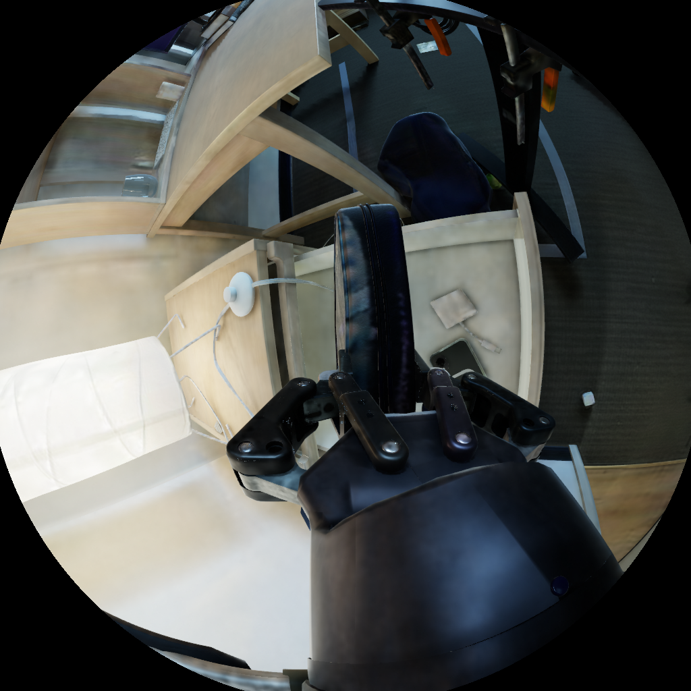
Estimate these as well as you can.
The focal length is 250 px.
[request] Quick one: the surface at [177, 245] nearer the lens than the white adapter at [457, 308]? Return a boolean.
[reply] false
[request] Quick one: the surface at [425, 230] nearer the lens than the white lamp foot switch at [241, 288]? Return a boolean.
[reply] true
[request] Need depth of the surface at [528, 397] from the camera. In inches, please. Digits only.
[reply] 8.5
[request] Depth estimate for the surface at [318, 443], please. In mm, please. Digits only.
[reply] 449
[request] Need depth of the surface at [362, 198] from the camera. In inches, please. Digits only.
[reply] 28.1
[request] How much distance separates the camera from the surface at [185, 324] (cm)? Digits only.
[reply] 54.1
